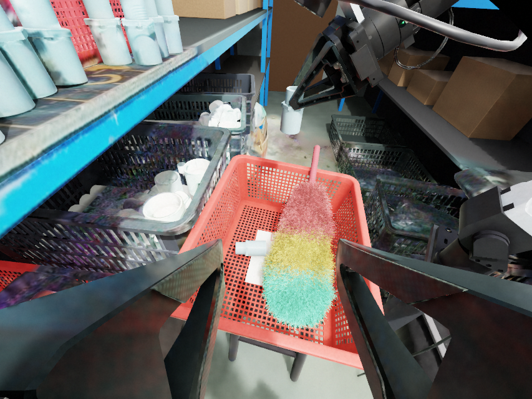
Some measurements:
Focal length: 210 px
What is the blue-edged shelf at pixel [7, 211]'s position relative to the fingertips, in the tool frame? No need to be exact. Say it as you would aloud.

sixteen centimetres to the left, one centimetre up, three centimetres forward

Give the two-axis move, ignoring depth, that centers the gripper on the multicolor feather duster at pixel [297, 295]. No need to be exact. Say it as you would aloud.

five centimetres to the right, eighteen centimetres down

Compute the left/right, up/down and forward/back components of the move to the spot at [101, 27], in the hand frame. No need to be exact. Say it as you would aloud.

nineteen centimetres to the left, sixteen centimetres up, twenty centimetres forward

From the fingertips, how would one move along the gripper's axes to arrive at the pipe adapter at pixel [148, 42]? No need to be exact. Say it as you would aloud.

fourteen centimetres to the left, fifteen centimetres up, twenty-two centimetres forward

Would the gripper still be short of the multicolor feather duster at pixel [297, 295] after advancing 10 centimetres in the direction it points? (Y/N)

Y

